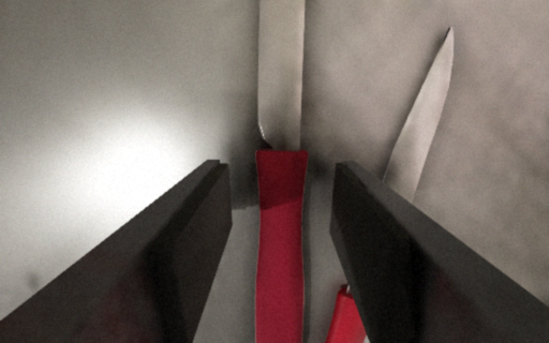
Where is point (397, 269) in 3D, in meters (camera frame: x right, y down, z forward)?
(0.018, 0.015, 0.034)

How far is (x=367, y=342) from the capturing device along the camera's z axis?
10.6 centimetres

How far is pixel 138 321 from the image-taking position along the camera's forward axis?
0.03 m

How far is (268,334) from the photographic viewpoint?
9.4 cm

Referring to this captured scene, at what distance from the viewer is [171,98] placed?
76 millimetres

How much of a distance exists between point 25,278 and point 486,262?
15.2 cm

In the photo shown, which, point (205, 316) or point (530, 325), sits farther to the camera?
point (205, 316)

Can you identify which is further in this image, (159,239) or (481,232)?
(481,232)

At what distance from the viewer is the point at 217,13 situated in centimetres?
7.0

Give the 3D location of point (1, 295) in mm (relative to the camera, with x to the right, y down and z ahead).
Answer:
(-118, 54, 99)

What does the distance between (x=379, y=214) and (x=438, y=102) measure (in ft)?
0.18

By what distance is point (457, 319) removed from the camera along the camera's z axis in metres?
0.03

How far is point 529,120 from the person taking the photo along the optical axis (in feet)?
0.26

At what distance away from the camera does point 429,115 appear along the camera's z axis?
0.07 meters

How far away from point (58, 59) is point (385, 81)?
0.346ft

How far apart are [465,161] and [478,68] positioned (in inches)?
1.21

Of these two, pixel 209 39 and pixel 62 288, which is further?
pixel 209 39
